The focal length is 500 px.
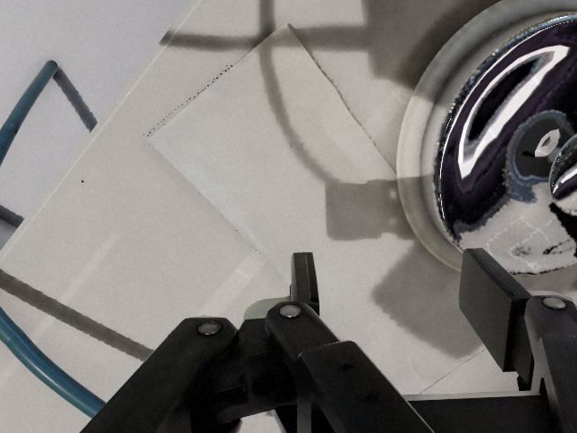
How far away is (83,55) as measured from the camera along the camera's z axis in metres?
0.36

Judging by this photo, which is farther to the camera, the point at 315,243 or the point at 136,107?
the point at 315,243

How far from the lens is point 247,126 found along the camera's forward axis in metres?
0.23

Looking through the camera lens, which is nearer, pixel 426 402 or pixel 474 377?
pixel 426 402

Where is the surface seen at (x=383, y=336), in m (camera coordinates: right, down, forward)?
(0.056, 0.071, 0.296)

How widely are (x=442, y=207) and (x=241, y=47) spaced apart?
11.7 cm

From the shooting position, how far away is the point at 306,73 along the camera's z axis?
0.23m

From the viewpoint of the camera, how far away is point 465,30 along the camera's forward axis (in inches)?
8.67

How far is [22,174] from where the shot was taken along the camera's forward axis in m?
0.39

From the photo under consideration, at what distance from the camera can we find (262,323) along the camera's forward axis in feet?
0.41

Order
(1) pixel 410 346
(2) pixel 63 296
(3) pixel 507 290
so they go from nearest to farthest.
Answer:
(3) pixel 507 290, (2) pixel 63 296, (1) pixel 410 346

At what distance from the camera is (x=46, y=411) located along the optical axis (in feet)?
0.91

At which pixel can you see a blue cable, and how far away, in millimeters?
(92, 407), 225 millimeters

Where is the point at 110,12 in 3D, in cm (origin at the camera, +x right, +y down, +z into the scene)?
(-12.4, -14.3, 35.7)

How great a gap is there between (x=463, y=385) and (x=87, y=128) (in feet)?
1.06

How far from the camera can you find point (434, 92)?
0.747 ft

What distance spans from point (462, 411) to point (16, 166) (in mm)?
386

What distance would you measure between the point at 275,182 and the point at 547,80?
13.1cm
